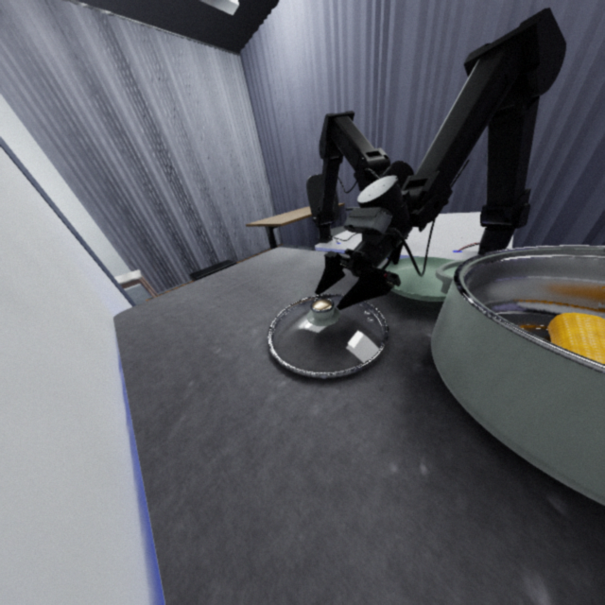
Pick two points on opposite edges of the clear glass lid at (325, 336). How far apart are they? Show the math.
True span ≈ 22.4 cm
Endpoints: (267, 336), (388, 336)
Span in the image = 388 - 267 = 121 px
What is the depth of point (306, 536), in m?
0.153
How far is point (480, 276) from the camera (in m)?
0.237
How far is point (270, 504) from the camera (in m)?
0.172
